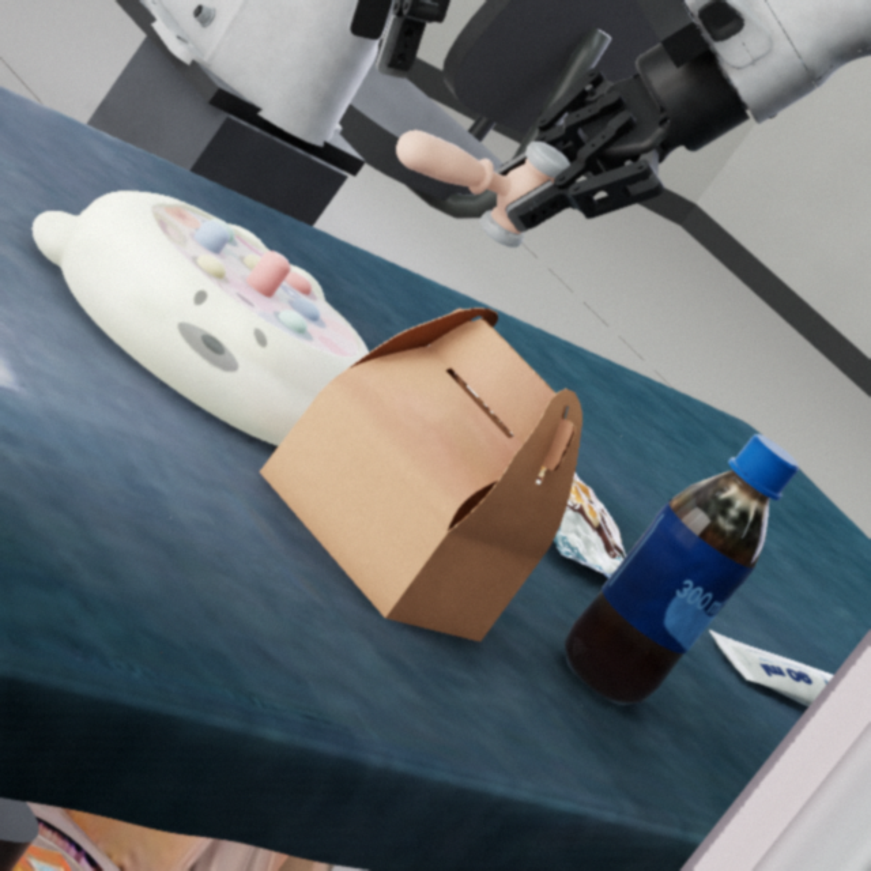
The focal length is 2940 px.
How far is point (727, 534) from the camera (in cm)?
155.3
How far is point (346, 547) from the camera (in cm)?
149.0
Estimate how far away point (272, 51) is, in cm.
229.7
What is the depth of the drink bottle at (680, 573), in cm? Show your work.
Physical size ≈ 13.9 cm
Edges: (592, 689), (749, 485)
Size in the image = sqrt((749 - 592)^2 + (689 - 485)^2) = 257 px
Distance from the camera = focal length * physical size / size in the image = 2940 * 13.9 / 257 = 159.0 cm
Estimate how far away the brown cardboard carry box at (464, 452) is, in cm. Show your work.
Physical size ≈ 14.0 cm
Edges: (344, 571), (540, 378)
Size in the image = sqrt((540 - 344)^2 + (571 - 378)^2) = 275 px
Distance from the camera = focal length * physical size / size in the image = 2940 * 14.0 / 275 = 149.7 cm
